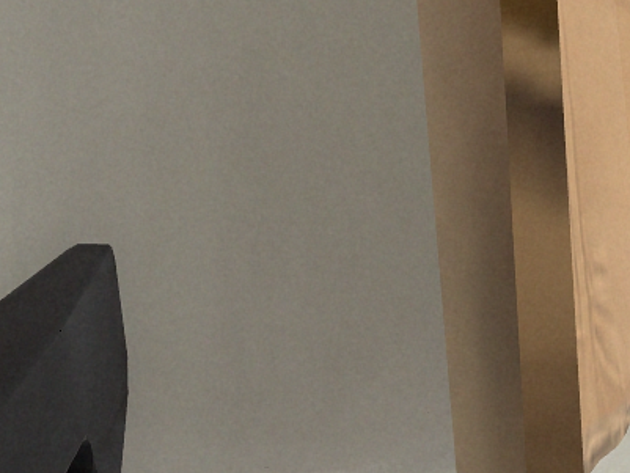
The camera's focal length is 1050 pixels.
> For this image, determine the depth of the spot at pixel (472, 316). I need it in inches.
3.3 in.
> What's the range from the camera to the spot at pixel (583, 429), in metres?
0.156 m.
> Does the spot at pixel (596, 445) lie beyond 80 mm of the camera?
Yes.
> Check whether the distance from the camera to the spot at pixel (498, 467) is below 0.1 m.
Yes.
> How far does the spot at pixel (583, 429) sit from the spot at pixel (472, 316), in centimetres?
8.1 cm.
